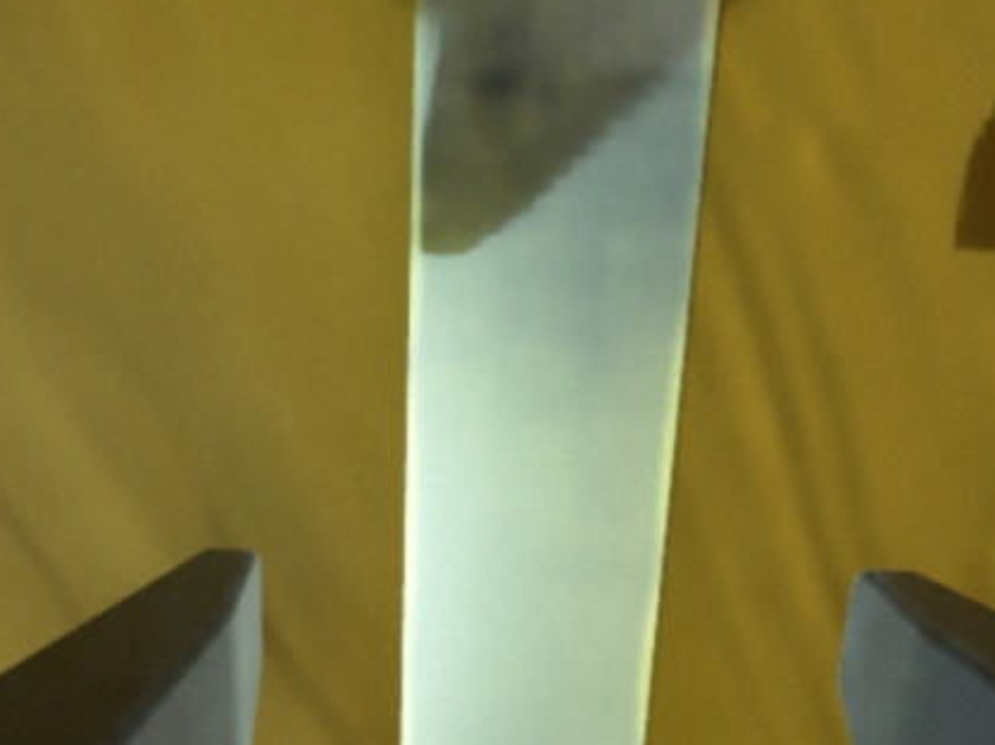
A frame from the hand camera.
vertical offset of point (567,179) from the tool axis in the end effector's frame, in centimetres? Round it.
up 3 centimetres

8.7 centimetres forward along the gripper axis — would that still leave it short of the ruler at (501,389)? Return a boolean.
false

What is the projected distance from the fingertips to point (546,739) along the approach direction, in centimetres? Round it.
4 centimetres

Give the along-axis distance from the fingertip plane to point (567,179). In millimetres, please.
34 millimetres

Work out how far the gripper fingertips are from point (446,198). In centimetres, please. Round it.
4 centimetres

